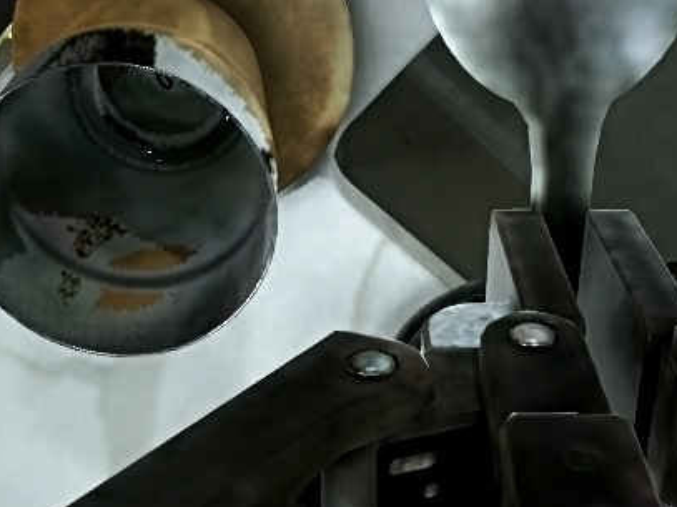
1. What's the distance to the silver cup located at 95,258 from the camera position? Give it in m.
About 0.289 m from the camera.
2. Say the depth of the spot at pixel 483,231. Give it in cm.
Somewhere near 46.8 cm.
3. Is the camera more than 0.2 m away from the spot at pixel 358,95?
yes
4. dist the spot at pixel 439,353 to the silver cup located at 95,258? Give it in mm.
Approximately 173 mm.
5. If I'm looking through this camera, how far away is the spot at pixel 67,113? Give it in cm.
32.3 cm.
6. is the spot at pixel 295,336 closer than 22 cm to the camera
no
